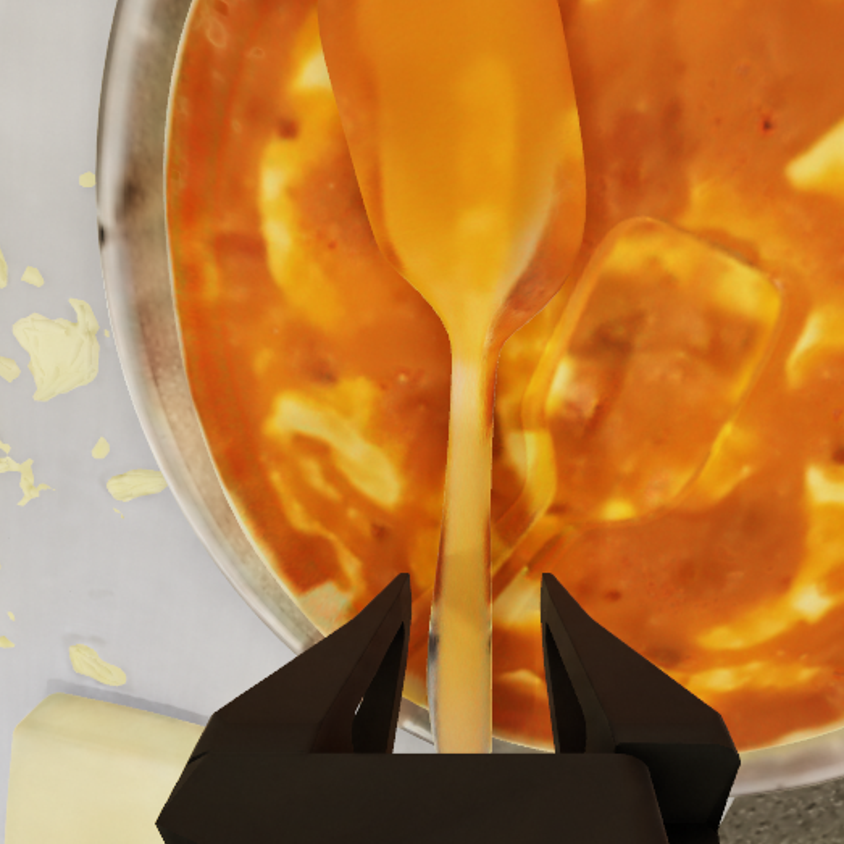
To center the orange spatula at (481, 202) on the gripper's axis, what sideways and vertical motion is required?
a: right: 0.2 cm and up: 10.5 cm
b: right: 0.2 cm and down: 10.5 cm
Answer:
a
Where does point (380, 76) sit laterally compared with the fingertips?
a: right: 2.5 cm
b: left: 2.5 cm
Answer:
b
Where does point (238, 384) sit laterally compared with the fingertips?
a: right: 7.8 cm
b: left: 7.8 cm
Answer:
b
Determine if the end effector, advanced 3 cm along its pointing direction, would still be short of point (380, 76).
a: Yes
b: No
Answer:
a
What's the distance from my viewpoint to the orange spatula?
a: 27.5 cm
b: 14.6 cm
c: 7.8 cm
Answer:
b
